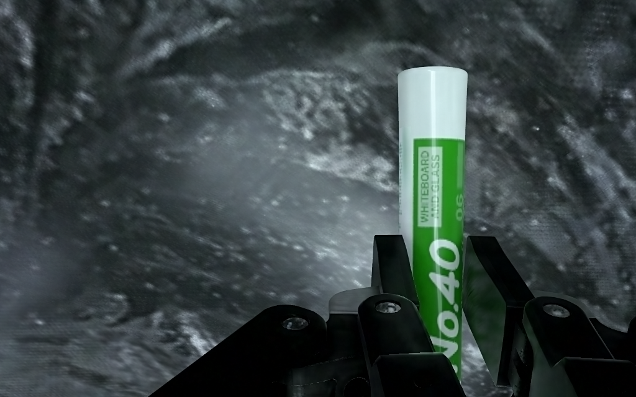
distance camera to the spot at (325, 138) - 255mm.
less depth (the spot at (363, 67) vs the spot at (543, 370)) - The spot at (543, 370).
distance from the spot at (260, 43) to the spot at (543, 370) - 161mm.
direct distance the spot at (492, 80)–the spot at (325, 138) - 68mm.
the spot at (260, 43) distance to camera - 233mm.
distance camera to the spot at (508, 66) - 236mm.
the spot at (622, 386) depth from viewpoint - 95mm.
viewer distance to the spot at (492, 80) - 240mm.
